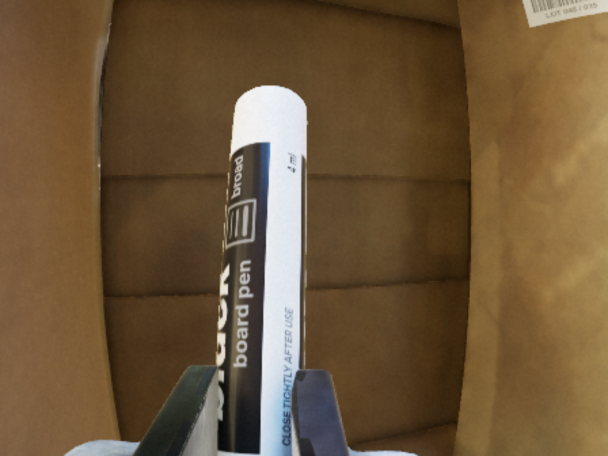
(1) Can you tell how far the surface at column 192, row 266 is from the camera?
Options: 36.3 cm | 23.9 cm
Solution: 36.3 cm
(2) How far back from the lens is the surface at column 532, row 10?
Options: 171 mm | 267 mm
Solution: 267 mm
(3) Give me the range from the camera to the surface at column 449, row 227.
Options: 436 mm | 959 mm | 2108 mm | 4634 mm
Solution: 436 mm
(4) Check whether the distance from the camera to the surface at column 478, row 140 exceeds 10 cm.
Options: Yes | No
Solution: Yes
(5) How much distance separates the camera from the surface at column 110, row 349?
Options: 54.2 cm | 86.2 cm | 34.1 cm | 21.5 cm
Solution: 34.1 cm
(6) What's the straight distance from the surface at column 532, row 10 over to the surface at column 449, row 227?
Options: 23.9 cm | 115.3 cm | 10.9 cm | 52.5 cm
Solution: 23.9 cm
